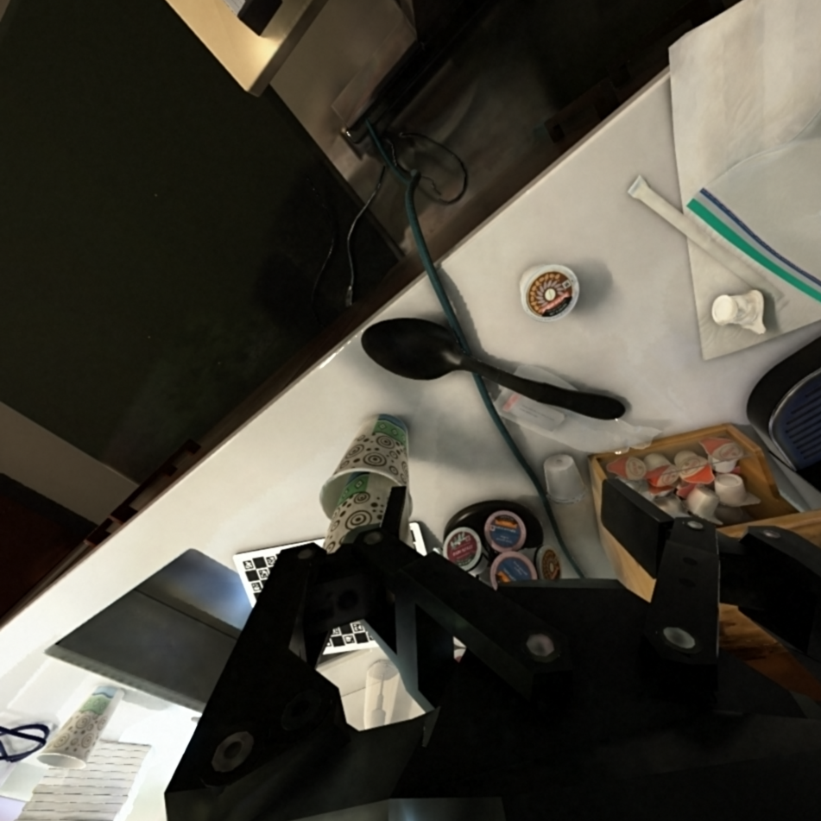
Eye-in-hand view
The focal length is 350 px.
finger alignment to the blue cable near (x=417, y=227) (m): left 0.04, up 0.18
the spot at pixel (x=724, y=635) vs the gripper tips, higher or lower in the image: lower
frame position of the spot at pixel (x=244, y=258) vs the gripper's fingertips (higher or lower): higher
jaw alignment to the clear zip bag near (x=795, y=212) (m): right 0.27, up 0.17
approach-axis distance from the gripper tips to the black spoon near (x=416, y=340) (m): 0.21
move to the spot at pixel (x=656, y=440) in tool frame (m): right 0.25, down 0.05, forward 0.25
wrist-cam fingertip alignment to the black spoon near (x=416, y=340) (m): left 0.05, up 0.07
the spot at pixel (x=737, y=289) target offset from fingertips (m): right 0.27, up 0.12, forward 0.18
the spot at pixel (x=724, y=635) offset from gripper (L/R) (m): right 0.23
